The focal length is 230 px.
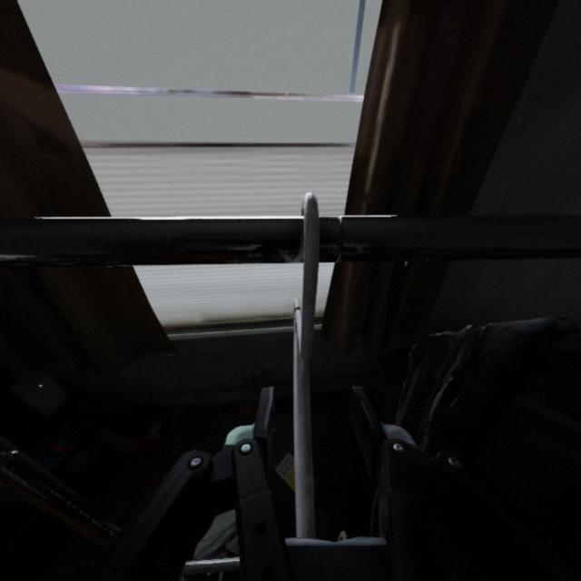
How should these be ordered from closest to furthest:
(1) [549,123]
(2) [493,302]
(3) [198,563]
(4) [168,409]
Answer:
(3) [198,563] < (1) [549,123] < (2) [493,302] < (4) [168,409]

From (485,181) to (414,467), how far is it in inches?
56.94

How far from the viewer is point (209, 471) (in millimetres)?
85

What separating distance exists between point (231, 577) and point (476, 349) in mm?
1093

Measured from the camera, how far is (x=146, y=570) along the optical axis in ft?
0.204

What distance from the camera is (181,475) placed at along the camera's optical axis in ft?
0.268

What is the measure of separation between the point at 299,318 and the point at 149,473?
5.850 ft

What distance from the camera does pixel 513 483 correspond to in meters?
0.374

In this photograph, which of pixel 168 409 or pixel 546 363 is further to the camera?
pixel 168 409

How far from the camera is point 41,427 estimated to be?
107.1 centimetres

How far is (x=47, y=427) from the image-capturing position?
3.516 feet

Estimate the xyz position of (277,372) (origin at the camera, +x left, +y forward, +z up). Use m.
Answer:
(0.095, 1.643, -0.592)

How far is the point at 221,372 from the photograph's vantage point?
1.573m

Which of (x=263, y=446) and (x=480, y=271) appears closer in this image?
(x=263, y=446)

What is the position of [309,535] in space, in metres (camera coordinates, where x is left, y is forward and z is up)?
(-0.009, 0.114, -0.123)

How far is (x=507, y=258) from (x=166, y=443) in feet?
6.443

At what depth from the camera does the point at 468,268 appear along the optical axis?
52.84 inches
